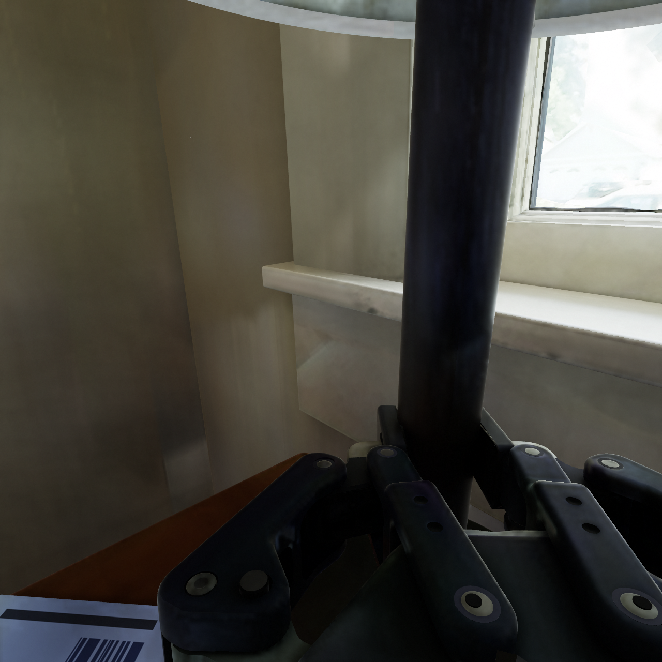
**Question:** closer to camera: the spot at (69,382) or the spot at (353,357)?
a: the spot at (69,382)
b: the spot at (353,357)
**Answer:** b

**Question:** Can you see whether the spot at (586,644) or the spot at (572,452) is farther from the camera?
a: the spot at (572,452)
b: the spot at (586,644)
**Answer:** a

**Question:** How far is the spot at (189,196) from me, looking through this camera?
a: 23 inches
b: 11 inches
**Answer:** a

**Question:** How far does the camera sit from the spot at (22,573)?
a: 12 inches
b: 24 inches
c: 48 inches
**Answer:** b

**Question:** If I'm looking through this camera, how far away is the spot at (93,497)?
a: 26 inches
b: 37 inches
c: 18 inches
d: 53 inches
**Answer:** a

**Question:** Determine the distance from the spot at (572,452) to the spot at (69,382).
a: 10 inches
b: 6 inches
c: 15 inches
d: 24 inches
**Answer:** d

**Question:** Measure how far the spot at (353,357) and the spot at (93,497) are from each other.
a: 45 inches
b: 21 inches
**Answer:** b

